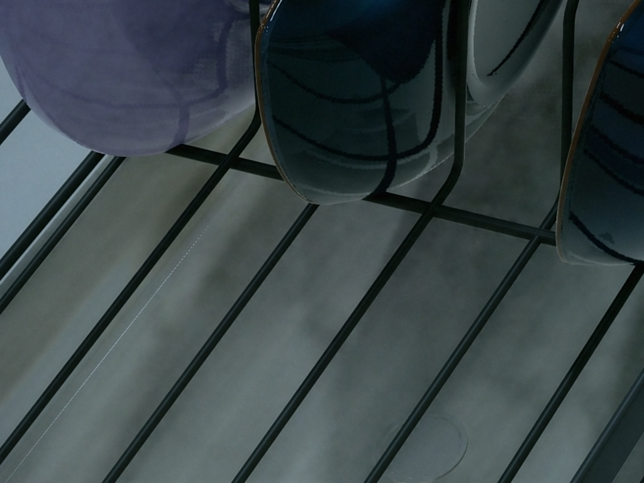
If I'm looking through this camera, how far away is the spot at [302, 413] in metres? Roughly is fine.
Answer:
It's 0.67 m away.
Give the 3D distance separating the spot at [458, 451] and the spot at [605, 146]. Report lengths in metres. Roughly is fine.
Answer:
Best guess: 0.14 m.
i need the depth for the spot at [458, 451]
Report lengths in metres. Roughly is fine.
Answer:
Looks like 0.65 m.
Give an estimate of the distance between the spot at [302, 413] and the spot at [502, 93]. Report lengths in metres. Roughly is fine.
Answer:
It's about 0.10 m.
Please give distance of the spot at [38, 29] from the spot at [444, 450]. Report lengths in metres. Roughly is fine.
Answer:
It comes to 0.15 m.
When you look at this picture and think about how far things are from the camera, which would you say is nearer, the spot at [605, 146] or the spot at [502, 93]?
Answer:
The spot at [605, 146] is closest.
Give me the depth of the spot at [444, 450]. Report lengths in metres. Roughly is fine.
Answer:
Depth: 0.65 m.
